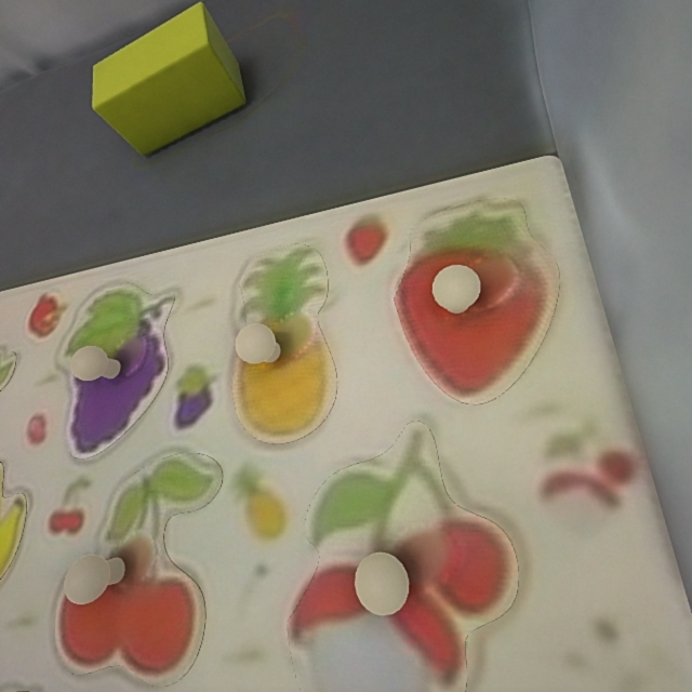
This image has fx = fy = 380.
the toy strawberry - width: 4.6 centimeters
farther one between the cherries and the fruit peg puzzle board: The cherries
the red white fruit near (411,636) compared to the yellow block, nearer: The red white fruit
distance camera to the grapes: 13.2 centimeters
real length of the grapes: 6.3 centimeters
